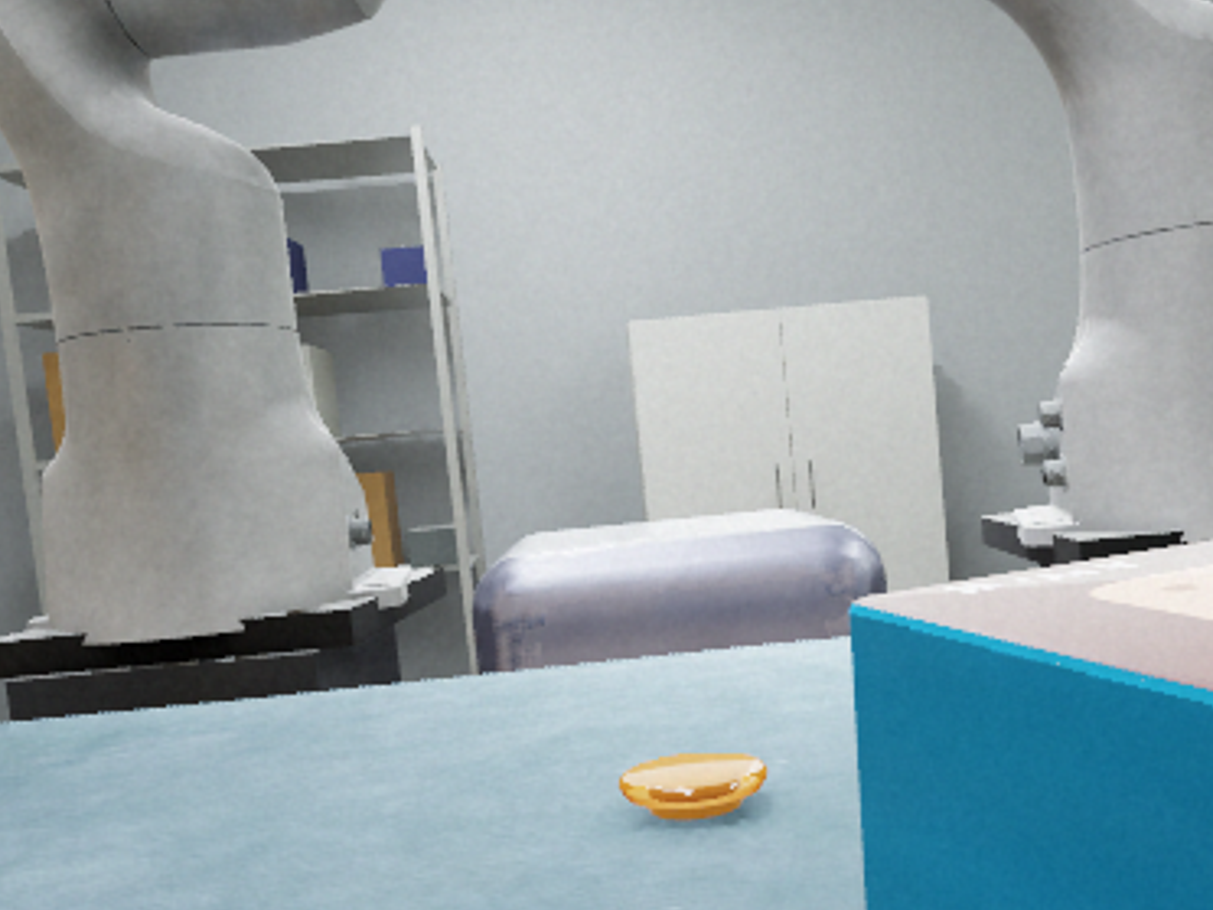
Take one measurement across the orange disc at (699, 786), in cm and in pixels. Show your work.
Real span: about 2.7 cm
Edge pixels: (620, 786), (758, 786)
Apparent span = 758 - 620 = 138 px
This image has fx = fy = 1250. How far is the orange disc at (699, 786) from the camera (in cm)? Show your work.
Distance from the camera = focal length * real span / apparent span = 1250 * 2.7 / 138 = 24.5 cm
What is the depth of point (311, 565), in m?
0.594
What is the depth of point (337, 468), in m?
0.609
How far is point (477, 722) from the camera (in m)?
0.358
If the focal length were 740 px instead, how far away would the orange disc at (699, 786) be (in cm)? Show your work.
Distance from the camera = focal length * real span / apparent span = 740 * 2.7 / 138 = 14.5 cm
